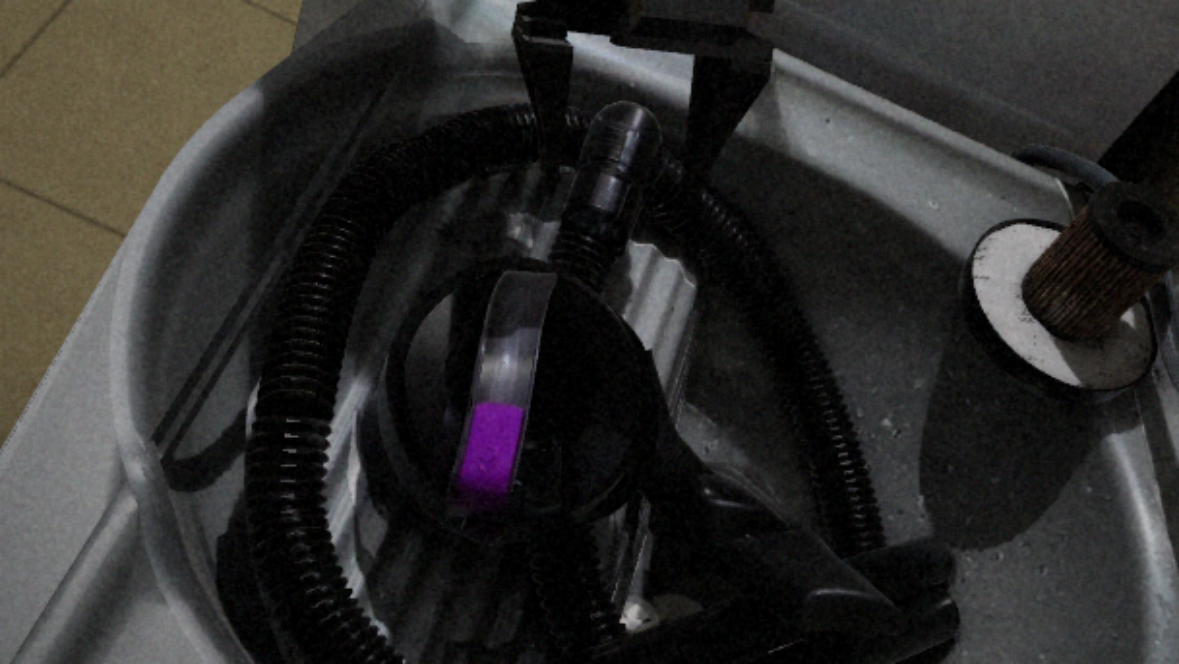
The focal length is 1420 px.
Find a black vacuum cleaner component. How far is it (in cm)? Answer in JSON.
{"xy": [506, 401], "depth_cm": 64.6}
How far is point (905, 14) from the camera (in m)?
1.09
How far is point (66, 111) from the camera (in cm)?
183.7
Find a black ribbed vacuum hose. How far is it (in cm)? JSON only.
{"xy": [326, 248], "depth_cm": 72.4}
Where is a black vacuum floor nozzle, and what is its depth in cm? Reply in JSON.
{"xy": [796, 573], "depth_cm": 74.9}
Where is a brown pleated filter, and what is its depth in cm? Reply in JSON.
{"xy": [1058, 310], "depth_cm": 85.8}
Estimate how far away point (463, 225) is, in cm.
85.4
